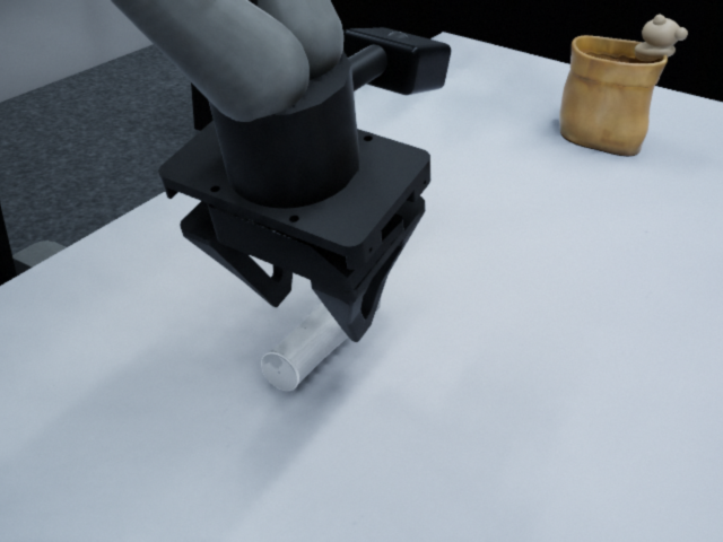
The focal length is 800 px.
What's the range from the camera to the brown container at pixel (x=603, y=88)?
63.3 centimetres.
How far does the point at (x=9, y=285) lie from the point of view of this shot?
46.8 centimetres.
Do you think the point at (x=521, y=346) or the point at (x=153, y=490) is closer to the camera?
The point at (x=153, y=490).
